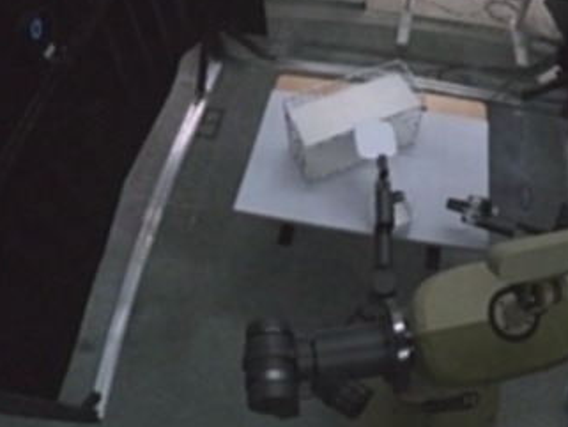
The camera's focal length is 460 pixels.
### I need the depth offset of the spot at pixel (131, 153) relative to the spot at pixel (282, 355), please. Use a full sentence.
Along the optical axis, the spot at pixel (131, 153) is offset behind the spot at pixel (282, 355) by 139 cm.

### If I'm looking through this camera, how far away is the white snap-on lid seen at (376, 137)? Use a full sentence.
The depth of the white snap-on lid seen at (376, 137) is 126 cm.

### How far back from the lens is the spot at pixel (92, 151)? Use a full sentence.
Looking through the camera, the spot at pixel (92, 151) is about 174 cm away.

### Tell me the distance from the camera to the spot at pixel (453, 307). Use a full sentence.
The camera is separated from the spot at pixel (453, 307) by 66 cm.

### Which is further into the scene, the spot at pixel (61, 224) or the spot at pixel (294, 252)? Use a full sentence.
Out of the spot at pixel (61, 224) and the spot at pixel (294, 252), the one further from the camera is the spot at pixel (294, 252).

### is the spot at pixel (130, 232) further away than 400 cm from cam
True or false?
False

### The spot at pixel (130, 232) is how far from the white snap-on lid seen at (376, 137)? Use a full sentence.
A string stretched from the white snap-on lid seen at (376, 137) to the spot at pixel (130, 232) would measure 139 cm.

